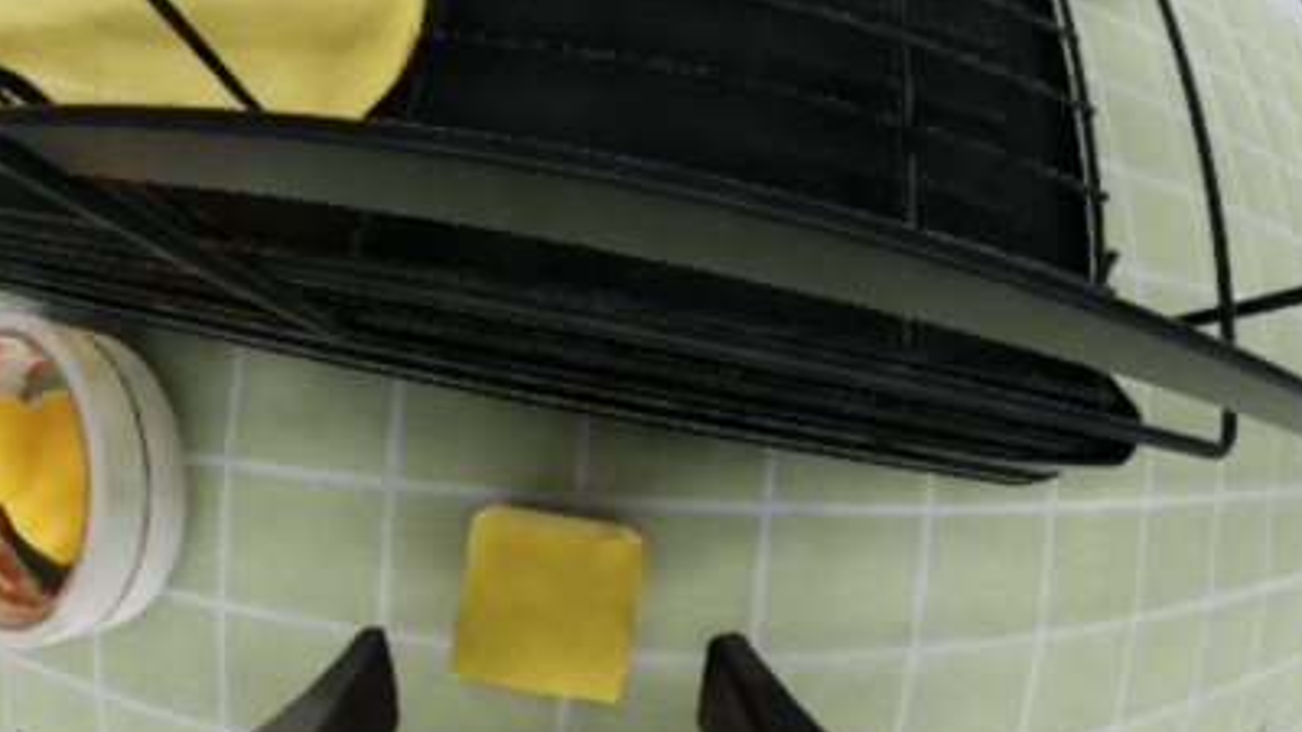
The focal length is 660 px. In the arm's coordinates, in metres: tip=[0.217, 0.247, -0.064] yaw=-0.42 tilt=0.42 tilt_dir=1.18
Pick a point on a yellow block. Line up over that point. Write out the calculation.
Yellow block: at (548, 629)
Where the gripper would land: (556, 676)
Offset right in the image ≈ -0.001 m
Offset up in the image ≈ 0.010 m
Image right, in the arm's axes = (cos(yaw), sin(yaw)) = (cos(-0.42), sin(-0.42)) = (0.913, -0.408)
Image up, in the arm's axes = (-sin(yaw), cos(yaw)) = (0.408, 0.913)
Move = offset right · image right + offset up · image up = -0.001 · (0.913, -0.408) + 0.010 · (0.408, 0.913) = (0.003, 0.010) m
Target = tip + move = (0.217, 0.247) + (0.003, 0.010) = (0.220, 0.257) m
Length of the move = √(0.003² + 0.010²) = 0.010 m
Lined up to begin with (within 0.02 m)? 0.010 < 0.02, so yes
